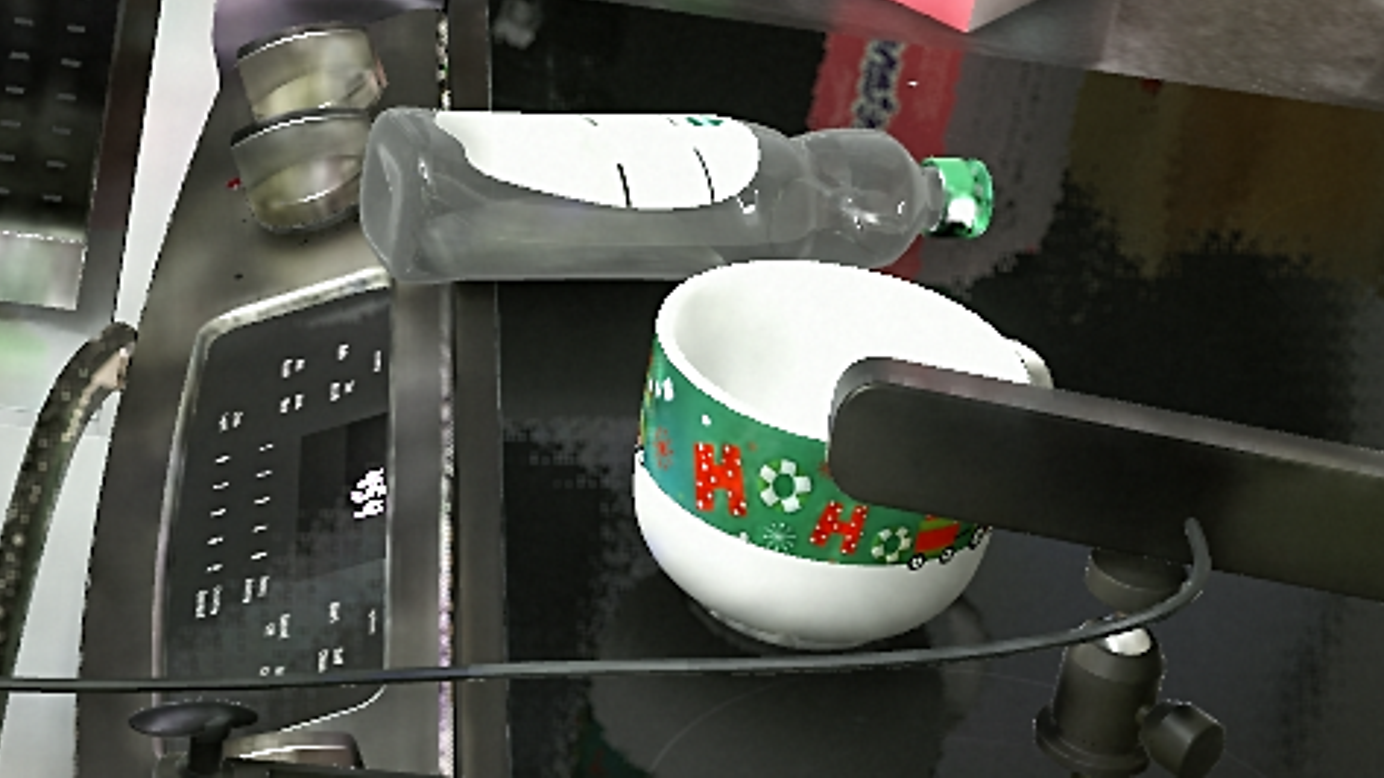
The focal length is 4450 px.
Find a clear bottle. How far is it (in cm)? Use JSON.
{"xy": [536, 223], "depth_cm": 157.5}
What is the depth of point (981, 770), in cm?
137.7
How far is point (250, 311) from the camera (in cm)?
162.7
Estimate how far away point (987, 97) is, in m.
1.85
